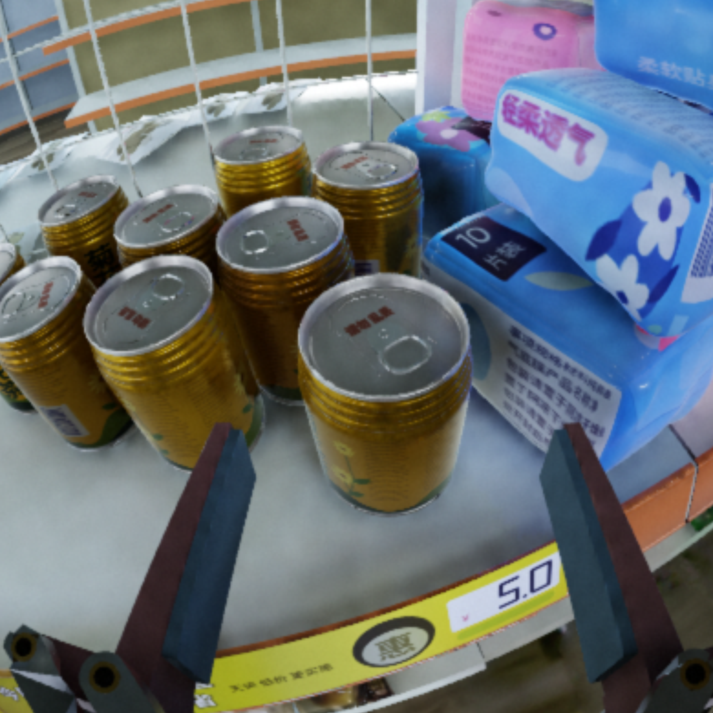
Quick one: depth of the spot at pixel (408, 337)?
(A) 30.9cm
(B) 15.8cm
(B)
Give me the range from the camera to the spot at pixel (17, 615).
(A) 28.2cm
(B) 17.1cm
(B)
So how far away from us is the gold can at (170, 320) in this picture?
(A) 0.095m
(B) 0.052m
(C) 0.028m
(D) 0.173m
(D)
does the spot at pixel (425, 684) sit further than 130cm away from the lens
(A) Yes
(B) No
(B)
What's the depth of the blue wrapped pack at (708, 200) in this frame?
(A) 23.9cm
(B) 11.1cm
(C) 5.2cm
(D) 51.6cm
(B)
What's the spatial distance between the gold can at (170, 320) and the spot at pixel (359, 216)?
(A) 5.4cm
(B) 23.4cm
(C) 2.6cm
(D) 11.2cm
(D)
